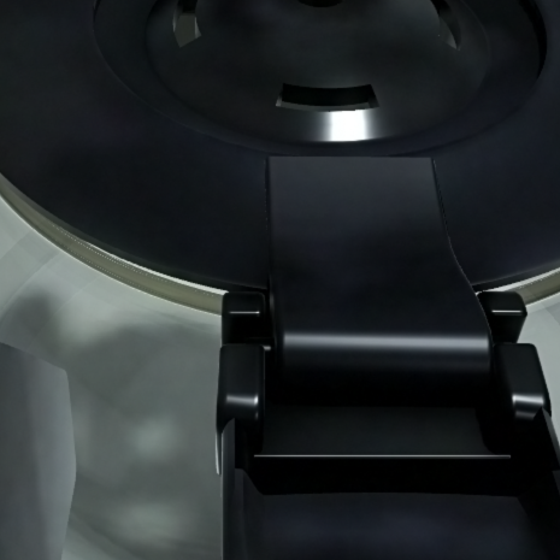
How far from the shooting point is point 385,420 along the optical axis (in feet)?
0.26

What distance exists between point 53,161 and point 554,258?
0.167ft

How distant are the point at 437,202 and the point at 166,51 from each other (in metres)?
0.04

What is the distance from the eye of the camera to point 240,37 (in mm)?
112

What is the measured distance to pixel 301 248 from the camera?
0.09 metres

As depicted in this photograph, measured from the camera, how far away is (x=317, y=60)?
109mm

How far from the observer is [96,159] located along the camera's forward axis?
9.8cm

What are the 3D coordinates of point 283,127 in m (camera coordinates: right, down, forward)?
(0.000, -0.017, 0.106)

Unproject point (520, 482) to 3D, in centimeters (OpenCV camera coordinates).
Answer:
(1.8, 1.5, 7.5)

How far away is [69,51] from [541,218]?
0.06 m

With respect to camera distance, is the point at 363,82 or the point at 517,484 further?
the point at 363,82

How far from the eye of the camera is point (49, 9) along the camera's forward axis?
11.5 centimetres

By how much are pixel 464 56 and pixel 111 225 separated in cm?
5.1

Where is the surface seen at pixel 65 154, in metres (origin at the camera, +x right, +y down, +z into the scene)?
(-0.023, -0.013, 0.098)

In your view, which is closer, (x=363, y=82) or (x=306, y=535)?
(x=306, y=535)

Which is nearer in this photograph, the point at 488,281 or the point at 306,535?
the point at 306,535

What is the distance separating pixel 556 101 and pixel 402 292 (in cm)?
3.8

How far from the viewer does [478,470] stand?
78 millimetres

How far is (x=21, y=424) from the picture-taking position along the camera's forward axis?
61 mm

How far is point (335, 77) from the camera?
10.8 centimetres
